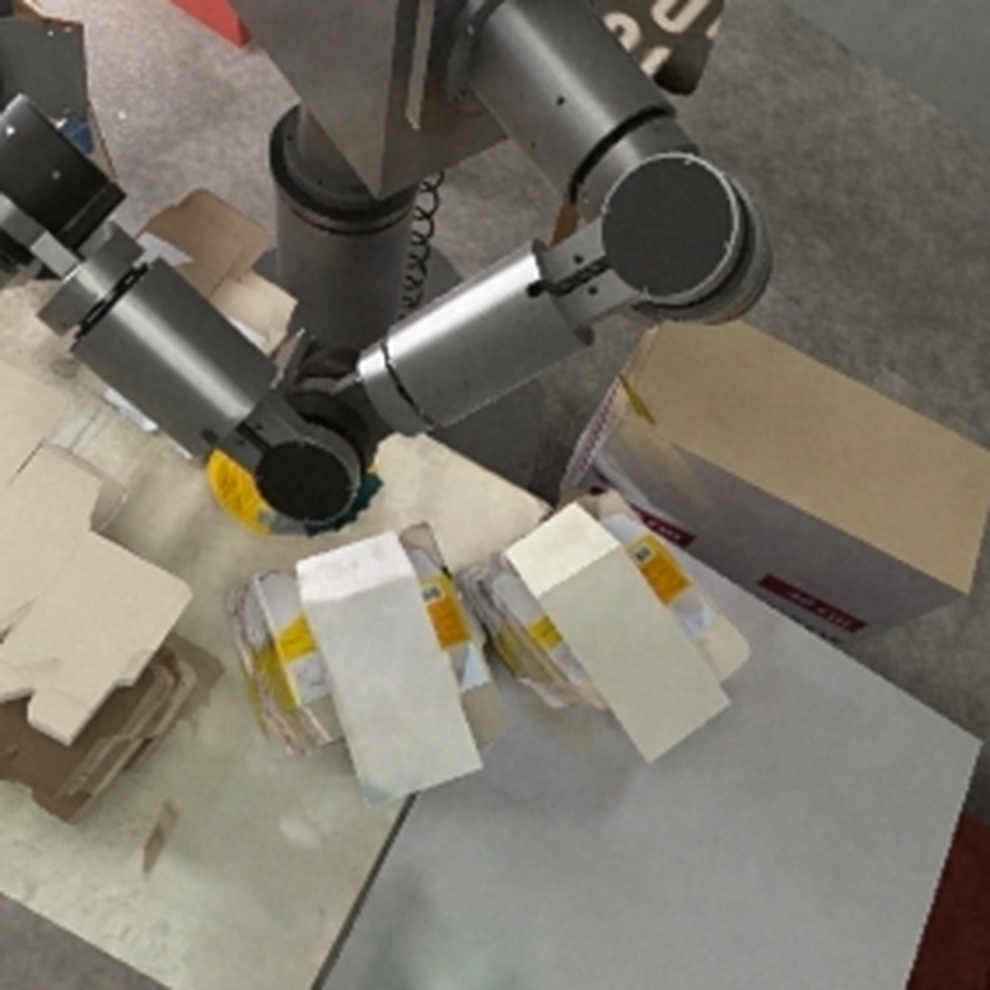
Query: What's the depth to the white folded sheet at (358, 648)? Use millimetres.
Result: The white folded sheet at (358, 648) appears at a camera distance of 993 mm.
Query: open gripper how much for the white folded sheet at (358, 648)? Use millimetres.
Result: The white folded sheet at (358, 648) is roughly 110 mm across.
Query: Tell me the actual length of the white folded sheet at (358, 648). Use millimetres.
Result: A ruler laid along the white folded sheet at (358, 648) would read about 250 mm.
